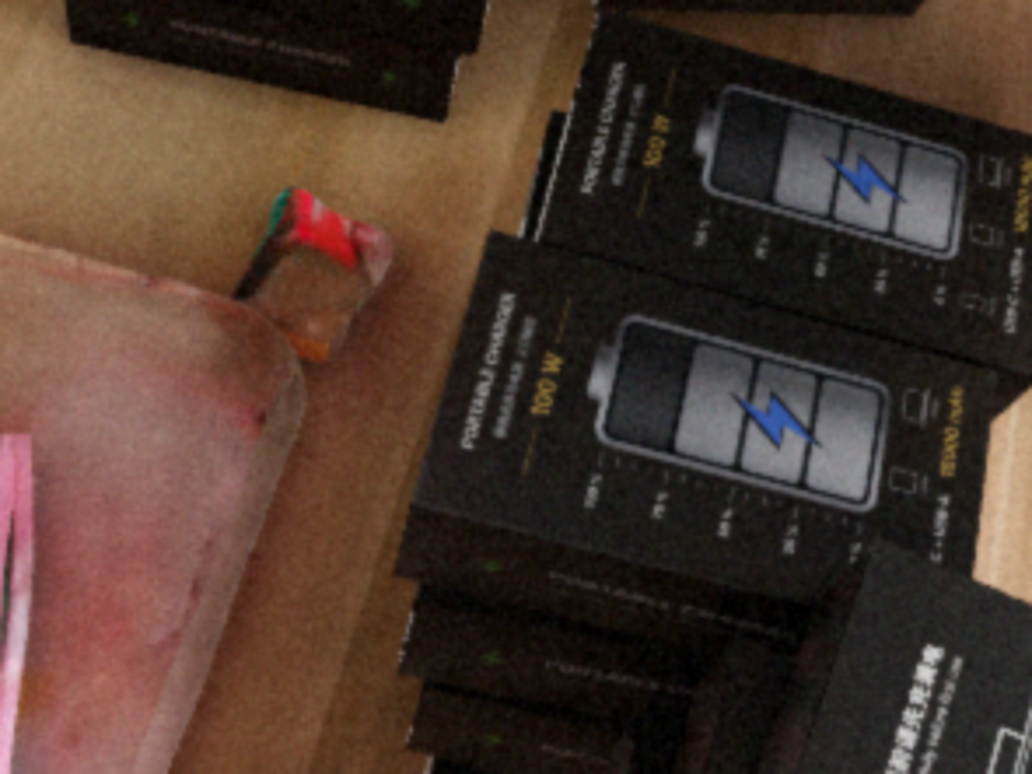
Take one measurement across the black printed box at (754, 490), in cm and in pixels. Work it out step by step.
Real size ~ 17.8 cm
Edge pixels: (441, 402), (975, 552)
Size in pixels = sqrt((975 - 441)**2 + (552 - 402)**2) = 555 px
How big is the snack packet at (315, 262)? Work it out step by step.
Real size ~ 6.1 cm
Edge pixels: (281, 332), (340, 213)
Size in pixels = sqrt((340 - 281)**2 + (332 - 213)**2) = 133 px
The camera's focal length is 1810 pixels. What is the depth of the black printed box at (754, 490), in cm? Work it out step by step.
Distance = focal length * real size / size in pixels = 1810 * 17.8 / 555 = 58.1 cm
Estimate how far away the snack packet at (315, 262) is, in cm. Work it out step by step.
Distance = focal length * real size / size in pixels = 1810 * 6.1 / 133 = 83.0 cm
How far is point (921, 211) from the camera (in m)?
0.65
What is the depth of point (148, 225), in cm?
83.1
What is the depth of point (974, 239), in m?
0.65
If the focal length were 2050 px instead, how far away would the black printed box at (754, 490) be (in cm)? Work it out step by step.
Distance = focal length * real size / size in pixels = 2050 * 17.8 / 555 = 65.7 cm
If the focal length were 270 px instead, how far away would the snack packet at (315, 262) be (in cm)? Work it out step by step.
Distance = focal length * real size / size in pixels = 270 * 6.1 / 133 = 12.4 cm
